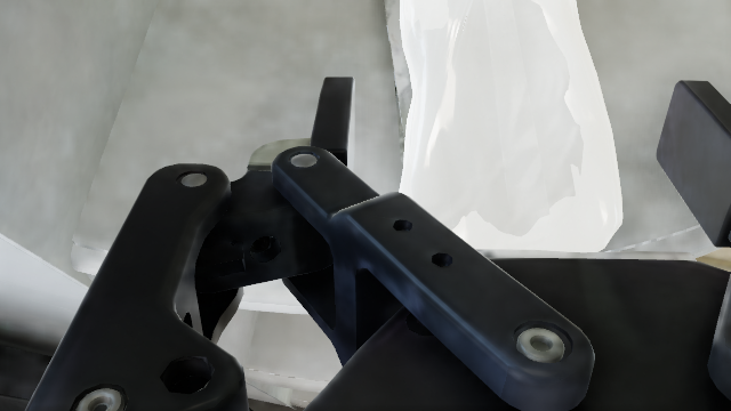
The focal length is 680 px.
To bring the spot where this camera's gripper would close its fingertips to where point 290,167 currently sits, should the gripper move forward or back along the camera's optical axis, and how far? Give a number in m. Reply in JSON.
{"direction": "back", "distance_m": 0.054}

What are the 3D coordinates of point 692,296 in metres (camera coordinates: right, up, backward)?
(0.045, -0.013, -0.095)

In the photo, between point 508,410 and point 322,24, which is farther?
point 322,24

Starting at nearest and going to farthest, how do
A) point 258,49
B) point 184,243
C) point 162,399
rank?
point 162,399 < point 184,243 < point 258,49

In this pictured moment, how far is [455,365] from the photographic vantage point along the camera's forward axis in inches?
3.30

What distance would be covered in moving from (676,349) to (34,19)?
0.133 m

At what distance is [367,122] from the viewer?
18.4 cm

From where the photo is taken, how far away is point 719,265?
2.636 feet

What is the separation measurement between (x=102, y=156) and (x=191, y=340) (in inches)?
4.46

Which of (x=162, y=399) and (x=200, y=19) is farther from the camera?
(x=200, y=19)

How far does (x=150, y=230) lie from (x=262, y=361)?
1.104ft

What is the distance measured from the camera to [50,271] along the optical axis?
18.5 cm

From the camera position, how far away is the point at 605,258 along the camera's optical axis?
10.2 centimetres

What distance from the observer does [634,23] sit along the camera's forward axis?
7.67 inches

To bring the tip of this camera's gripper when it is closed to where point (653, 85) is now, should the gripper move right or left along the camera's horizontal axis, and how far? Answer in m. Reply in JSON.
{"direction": "right", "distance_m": 0.045}

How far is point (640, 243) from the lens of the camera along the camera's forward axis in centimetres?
17.3

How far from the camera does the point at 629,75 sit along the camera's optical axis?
0.189 metres

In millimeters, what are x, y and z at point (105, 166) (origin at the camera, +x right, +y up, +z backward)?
(-69, 10, -180)

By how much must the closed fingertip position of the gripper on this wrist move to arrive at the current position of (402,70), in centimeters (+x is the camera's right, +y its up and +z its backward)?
(-2.4, 1.1, -1.5)

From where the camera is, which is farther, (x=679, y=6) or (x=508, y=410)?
(x=679, y=6)

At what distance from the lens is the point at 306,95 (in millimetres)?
187

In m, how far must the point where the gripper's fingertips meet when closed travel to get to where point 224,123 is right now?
0.074

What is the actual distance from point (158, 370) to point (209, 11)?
141 mm

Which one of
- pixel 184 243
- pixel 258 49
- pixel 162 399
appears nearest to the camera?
pixel 162 399

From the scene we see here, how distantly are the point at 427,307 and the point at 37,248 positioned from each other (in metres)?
0.111

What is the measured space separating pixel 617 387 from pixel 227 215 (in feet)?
0.217

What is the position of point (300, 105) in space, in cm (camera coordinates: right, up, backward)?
(-1.8, 2.7, -18.6)
